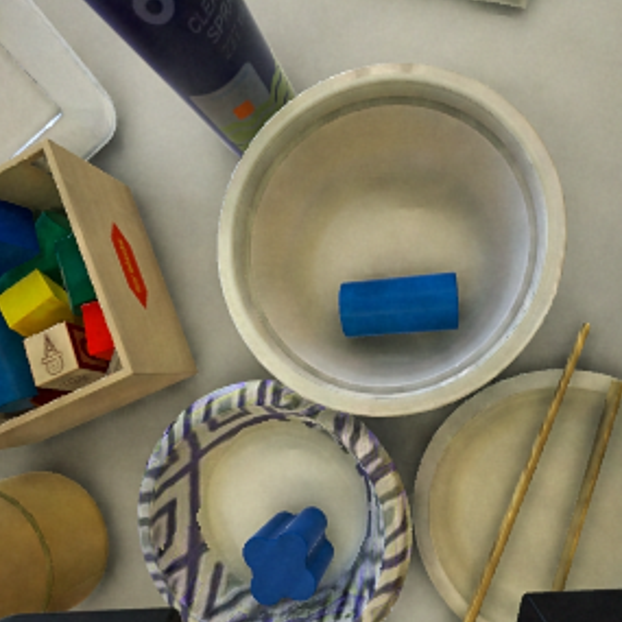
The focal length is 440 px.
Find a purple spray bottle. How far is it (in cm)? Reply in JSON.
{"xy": [206, 42], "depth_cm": 17.2}
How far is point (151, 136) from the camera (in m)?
0.279
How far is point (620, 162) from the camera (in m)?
0.228
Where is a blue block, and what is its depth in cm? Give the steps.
Location: (393, 313)
Edge pixels: (338, 309), (457, 300)
Size in the image = sqrt((457 - 338)^2 + (309 - 300)^2) = 119 px
Physical size: about 5.9 cm
Distance = focal length * physical size / size in the image = 440 * 5.9 / 119 = 21.8 cm
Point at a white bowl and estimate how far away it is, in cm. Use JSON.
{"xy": [293, 210], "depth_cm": 23.7}
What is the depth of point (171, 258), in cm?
27.8
